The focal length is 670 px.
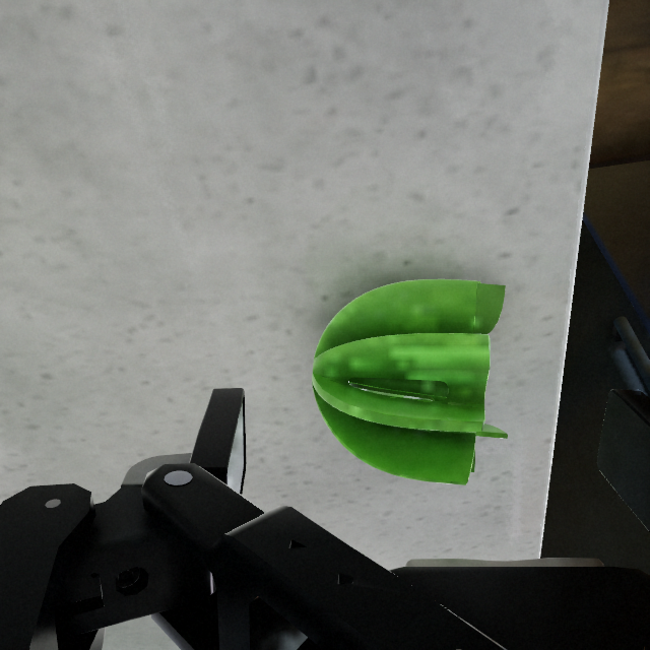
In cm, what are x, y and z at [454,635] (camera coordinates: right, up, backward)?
(1.4, -3.4, -7.3)

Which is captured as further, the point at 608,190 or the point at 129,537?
the point at 608,190

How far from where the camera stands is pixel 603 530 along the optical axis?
0.649 m

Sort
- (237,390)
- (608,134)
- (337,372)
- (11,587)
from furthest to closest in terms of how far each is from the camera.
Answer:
1. (608,134)
2. (337,372)
3. (237,390)
4. (11,587)

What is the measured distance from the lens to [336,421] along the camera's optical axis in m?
0.188

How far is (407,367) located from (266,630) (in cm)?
9.3

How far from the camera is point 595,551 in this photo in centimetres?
63.6

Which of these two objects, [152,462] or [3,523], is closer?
[3,523]

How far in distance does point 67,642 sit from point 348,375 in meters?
0.099

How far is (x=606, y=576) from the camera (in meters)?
0.094

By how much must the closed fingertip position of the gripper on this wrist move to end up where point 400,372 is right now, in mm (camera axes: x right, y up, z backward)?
(-3, 8, -7)

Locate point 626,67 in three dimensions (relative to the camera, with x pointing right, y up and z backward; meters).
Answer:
(0.498, 0.426, -1.104)

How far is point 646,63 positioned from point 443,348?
1.146 m

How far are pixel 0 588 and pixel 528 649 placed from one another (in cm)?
6.6

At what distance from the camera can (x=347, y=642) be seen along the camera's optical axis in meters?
0.073

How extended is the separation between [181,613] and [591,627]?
65mm

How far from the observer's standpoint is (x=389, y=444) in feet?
0.609

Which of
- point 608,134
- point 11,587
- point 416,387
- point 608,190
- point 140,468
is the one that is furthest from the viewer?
point 608,134

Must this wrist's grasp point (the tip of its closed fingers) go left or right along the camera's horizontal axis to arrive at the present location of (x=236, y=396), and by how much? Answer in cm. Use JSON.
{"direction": "left", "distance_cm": 4.2}

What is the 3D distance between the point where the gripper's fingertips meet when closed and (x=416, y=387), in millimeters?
42

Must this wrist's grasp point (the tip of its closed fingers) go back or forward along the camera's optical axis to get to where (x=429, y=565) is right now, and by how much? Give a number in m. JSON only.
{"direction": "back", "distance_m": 0.075}

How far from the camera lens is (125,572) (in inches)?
4.24

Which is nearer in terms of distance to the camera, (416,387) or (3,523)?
(3,523)

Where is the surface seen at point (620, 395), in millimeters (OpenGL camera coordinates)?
(67, -16, -152)

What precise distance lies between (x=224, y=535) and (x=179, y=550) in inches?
0.83

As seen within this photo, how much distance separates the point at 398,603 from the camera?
77mm

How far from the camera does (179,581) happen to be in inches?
4.29
